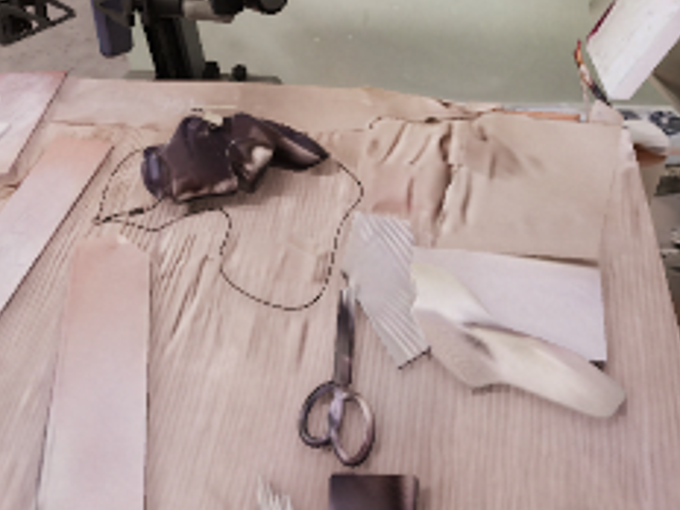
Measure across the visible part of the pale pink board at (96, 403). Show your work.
Actual size ≈ 12.9 cm
Edge pixels: (50, 400), (149, 407)
Apparent size = sqrt((149 - 50)^2 + (407 - 400)^2) = 99 px
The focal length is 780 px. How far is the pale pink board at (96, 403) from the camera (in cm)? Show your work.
Depth = focal length * actual size / apparent size = 780 * 12.9 / 99 = 101.6 cm
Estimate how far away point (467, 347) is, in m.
0.966
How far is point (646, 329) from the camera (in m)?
0.996
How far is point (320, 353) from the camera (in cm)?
100.9
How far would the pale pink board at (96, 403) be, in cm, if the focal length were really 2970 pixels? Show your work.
Depth = focal length * actual size / apparent size = 2970 * 12.9 / 99 = 387.0 cm
